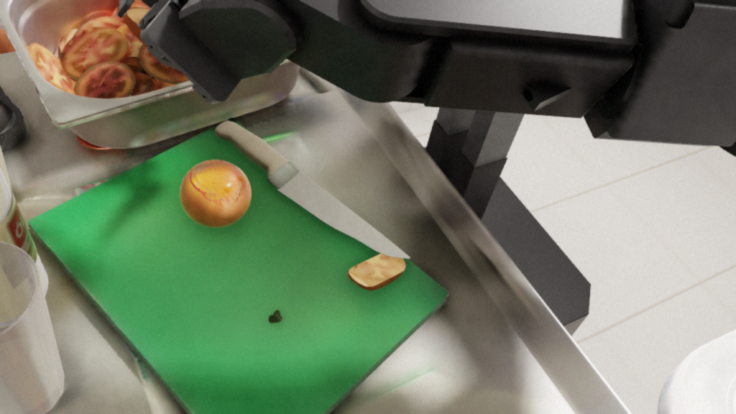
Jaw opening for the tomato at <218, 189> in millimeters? Approximately 67 millimetres.
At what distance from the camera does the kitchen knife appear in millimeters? Approximately 647 millimetres.
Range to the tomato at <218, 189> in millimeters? The depth is 581 millimetres.
